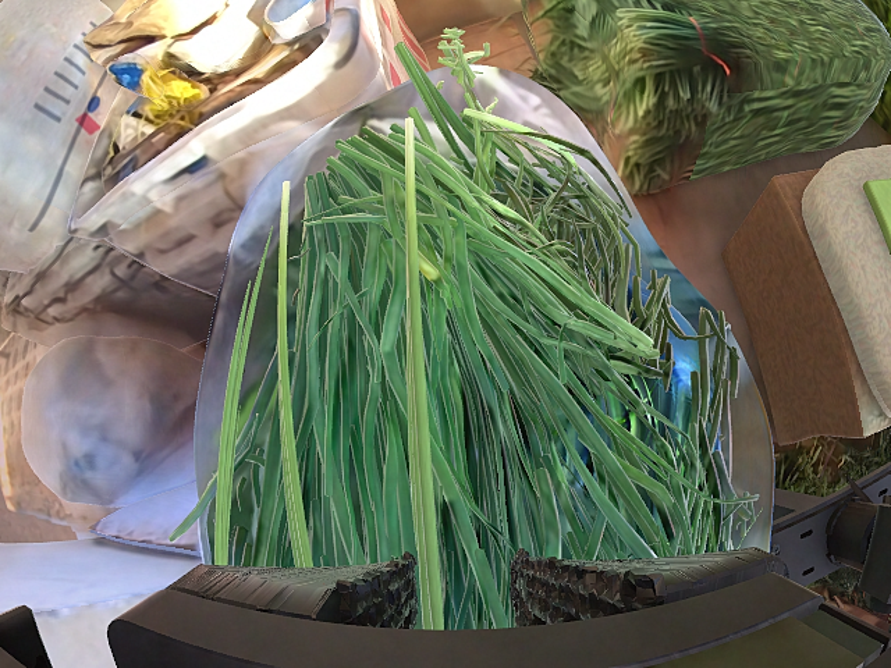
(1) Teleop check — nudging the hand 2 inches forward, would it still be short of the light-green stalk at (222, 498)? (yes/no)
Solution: Yes.
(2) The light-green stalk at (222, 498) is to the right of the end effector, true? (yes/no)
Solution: No.
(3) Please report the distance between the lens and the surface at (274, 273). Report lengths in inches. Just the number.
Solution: 13.8
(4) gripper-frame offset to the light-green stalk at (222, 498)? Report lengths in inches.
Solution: 5.1 to the left, 0.4 down, 3.7 forward
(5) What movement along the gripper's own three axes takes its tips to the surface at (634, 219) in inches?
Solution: 6.0 to the right, 7.4 up, 7.4 forward
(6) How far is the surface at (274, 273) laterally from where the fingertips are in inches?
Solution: 6.3 to the left
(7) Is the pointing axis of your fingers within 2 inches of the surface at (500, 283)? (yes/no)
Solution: No.
